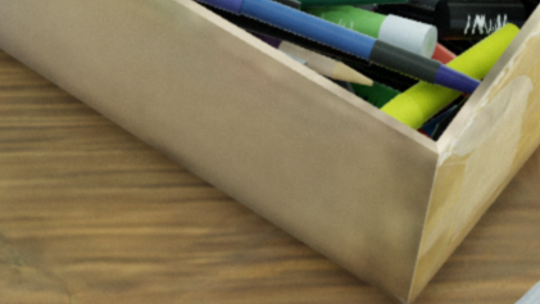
<question>Report the point-to-point distance between the surface at (x=327, y=254) and the surface at (x=536, y=209). Reply in plain English.</question>
<answer>They're about 0.09 m apart.</answer>
<question>How far does the camera sit from the surface at (x=50, y=132)? Reply in plain English.</question>
<answer>The camera is 1.36 m from the surface at (x=50, y=132).</answer>
<question>I'd like the distance from the camera to the surface at (x=327, y=254). Reply in plain English.</question>
<answer>Somewhere near 1.34 m.</answer>
<question>What's the z-distance of the surface at (x=491, y=145) from the camera? Reply in plain English.</question>
<answer>Close to 1.31 m.</answer>
